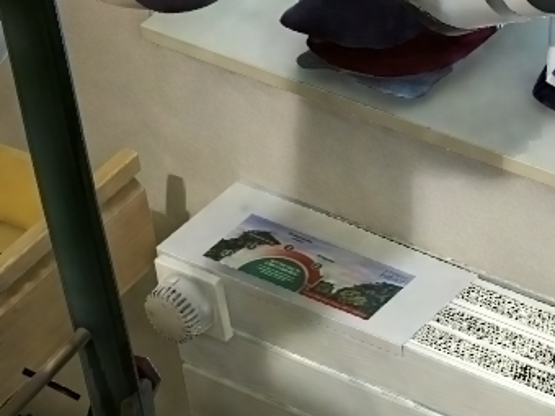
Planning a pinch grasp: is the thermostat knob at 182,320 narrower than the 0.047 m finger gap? no
